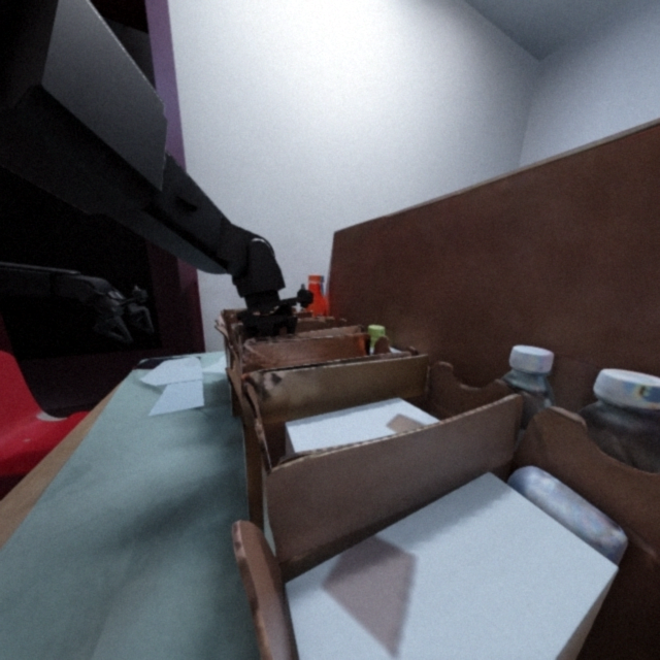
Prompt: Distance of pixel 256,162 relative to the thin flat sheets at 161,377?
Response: 125.0 cm

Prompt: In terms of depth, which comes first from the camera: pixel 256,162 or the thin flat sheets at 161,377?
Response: The thin flat sheets at 161,377

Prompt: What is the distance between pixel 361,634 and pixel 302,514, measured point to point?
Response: 4.8 cm

